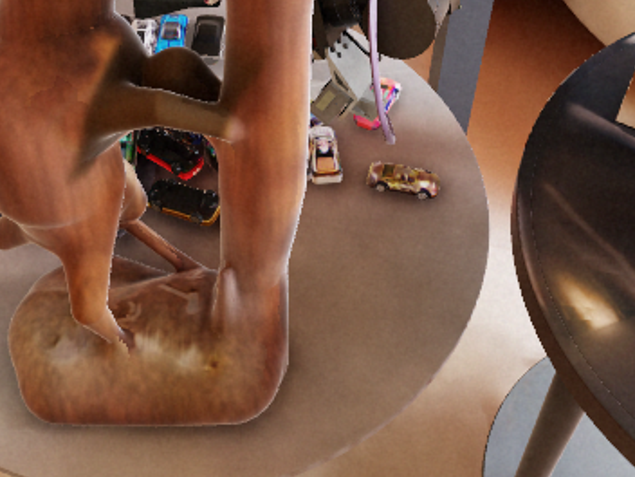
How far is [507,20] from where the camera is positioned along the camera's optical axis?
175.0cm

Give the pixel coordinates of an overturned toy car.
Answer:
(204,212)

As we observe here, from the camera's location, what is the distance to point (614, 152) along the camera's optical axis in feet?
2.630

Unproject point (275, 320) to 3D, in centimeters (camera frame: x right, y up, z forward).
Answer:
(-3.3, -6.3, 82.5)

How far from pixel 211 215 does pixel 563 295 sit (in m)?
0.361

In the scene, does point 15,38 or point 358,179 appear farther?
point 358,179

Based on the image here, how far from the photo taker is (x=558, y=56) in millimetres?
1702

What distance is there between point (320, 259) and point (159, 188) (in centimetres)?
16.5

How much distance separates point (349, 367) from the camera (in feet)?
2.946

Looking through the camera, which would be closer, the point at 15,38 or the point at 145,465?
the point at 15,38

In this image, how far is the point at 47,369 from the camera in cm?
82.4

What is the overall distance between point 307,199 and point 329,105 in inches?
4.76

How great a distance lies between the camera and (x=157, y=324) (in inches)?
32.48

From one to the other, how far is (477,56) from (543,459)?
2.240ft

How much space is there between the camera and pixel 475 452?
1.283 meters

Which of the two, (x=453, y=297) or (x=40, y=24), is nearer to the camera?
(x=40, y=24)

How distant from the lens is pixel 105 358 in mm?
817

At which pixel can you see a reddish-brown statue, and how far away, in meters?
(112, 308), 0.834 meters

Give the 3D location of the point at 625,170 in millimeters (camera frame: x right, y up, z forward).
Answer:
(226, 50, 791)
